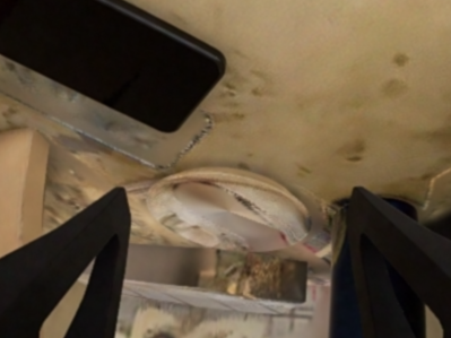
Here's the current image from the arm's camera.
For the fingers to line up with the grey box seen at (x=198, y=269), the hand should shift 38 mm to the left.
The lateral shift required before the jaws line up with the surface at (x=210, y=58) is 14 mm to the left.
Measured from the fingertips, the round dish seen at (x=211, y=213) is 227 mm away.
The approach-axis offset between the TCP and the grey box seen at (x=198, y=269) is 174 mm.
The off-center distance of the surface at (x=283, y=196) from the gripper centerline is 38 mm to the right.
Projected onto the approach axis, the distance from the fingertips to the surface at (x=283, y=196) comes to 140 mm.
